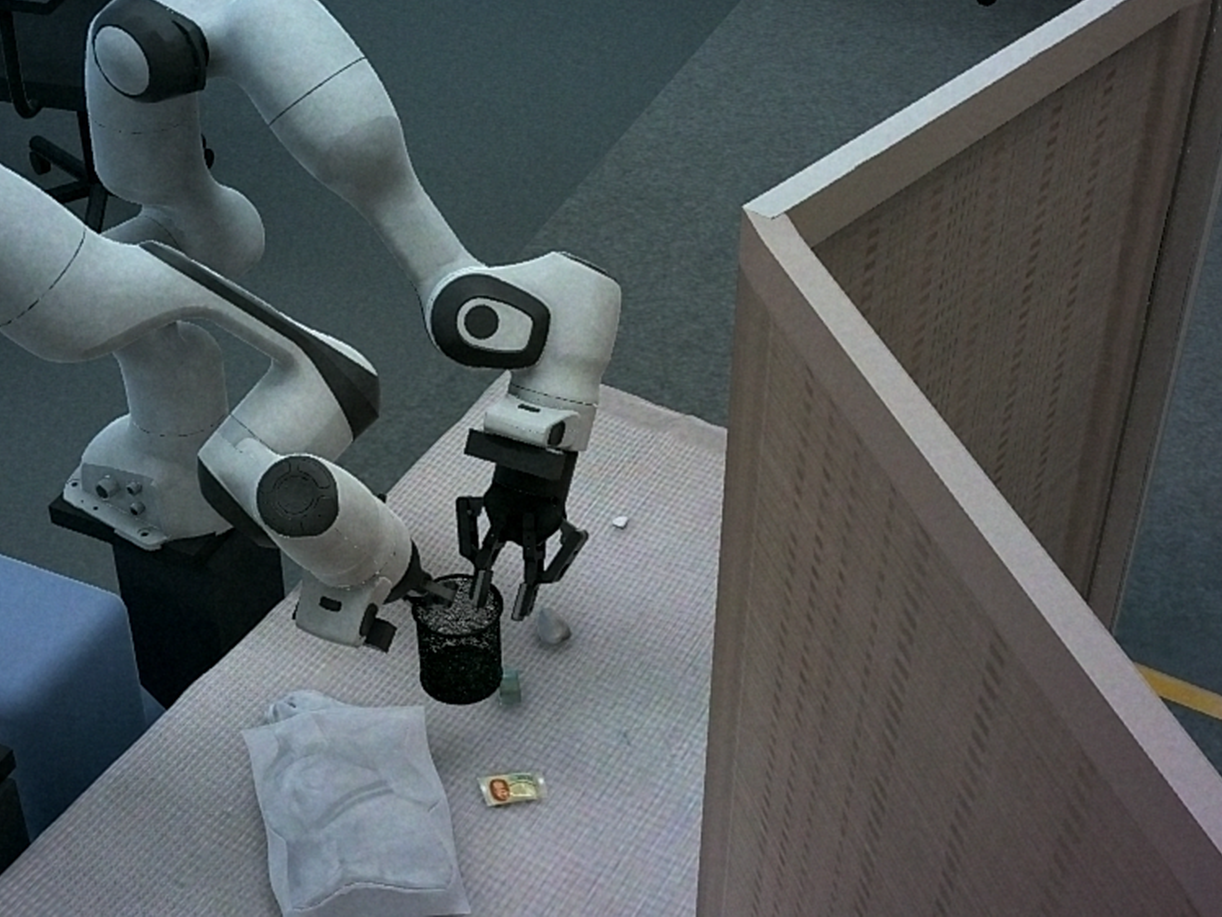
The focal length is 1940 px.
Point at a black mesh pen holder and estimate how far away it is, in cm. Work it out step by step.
Position in the image: (464, 675)
Endpoints: (457, 573), (457, 706)
Apparent size = 706 - 573 = 133 px
Physical size ≈ 13.1 cm
Depth = focal length · physical size / apparent size = 1940 · 13.1 / 133 = 191.1 cm
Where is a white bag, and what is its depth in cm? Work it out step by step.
Position in the image: (379, 813)
Endpoints: (266, 836), (447, 800)
Apparent size = √((447 - 266)² + (836 - 800)²) = 185 px
Physical size ≈ 18.0 cm
Depth = focal length · physical size / apparent size = 1940 · 18.0 / 185 = 188.8 cm
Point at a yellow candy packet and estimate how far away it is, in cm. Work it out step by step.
Position in the image: (500, 788)
Endpoints: (482, 792), (545, 784)
Apparent size = √((545 - 482)² + (792 - 784)²) = 64 px
Physical size ≈ 6.5 cm
Depth = focal length · physical size / apparent size = 1940 · 6.5 / 64 = 197.0 cm
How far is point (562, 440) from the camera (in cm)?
181.9
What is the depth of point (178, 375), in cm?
211.6
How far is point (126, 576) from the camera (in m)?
2.318
